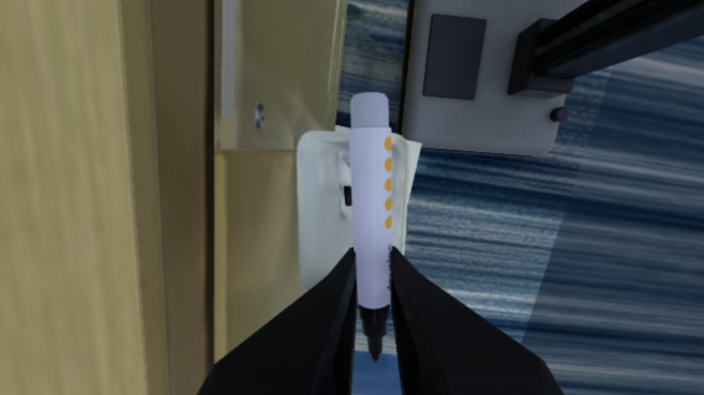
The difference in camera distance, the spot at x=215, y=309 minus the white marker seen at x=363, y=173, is seven centimetres.
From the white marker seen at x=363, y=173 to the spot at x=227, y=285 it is fifteen centimetres.
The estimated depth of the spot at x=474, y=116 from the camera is sixty-nine centimetres.
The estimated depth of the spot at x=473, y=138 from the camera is seventy centimetres.
